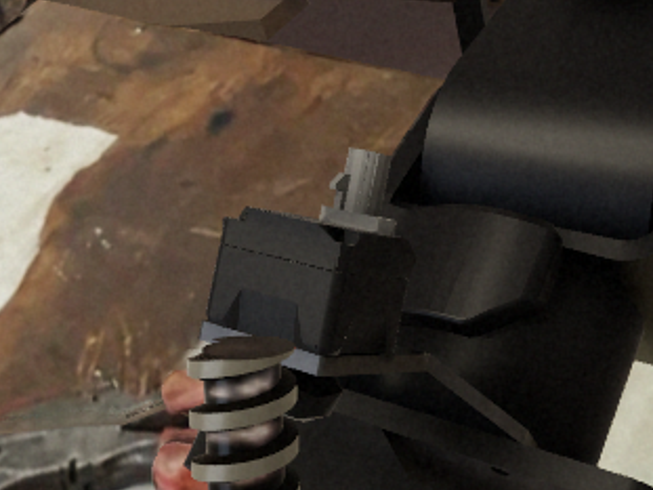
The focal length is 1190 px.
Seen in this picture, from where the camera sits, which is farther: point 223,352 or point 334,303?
point 334,303

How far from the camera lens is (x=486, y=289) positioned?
25.4 centimetres

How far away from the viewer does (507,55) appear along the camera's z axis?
0.295 meters

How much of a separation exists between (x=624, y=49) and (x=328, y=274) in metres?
0.132

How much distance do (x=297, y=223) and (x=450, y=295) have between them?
74mm

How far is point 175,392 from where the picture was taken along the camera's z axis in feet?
1.509

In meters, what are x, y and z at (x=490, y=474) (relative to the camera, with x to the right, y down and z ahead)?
(0.034, 0.047, 0.246)

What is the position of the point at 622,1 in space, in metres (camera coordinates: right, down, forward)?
(0.075, -0.061, 0.302)

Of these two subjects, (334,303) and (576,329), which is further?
(576,329)

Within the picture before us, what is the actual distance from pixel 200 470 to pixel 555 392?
17.6cm

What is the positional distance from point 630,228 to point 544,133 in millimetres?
29

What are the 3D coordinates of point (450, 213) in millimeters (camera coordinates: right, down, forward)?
(28, -7, 268)

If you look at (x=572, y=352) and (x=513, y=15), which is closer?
(x=572, y=352)

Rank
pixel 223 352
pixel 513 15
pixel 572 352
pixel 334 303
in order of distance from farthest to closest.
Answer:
1. pixel 513 15
2. pixel 572 352
3. pixel 334 303
4. pixel 223 352

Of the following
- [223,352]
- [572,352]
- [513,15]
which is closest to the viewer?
[223,352]

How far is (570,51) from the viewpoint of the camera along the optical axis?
0.290 metres

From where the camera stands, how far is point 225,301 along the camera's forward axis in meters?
0.197

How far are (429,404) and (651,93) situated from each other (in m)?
0.090

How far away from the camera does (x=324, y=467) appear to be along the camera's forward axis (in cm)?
25.3

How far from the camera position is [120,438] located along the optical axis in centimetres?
45.6

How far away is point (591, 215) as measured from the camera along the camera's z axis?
272 millimetres

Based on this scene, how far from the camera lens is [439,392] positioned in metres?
0.229
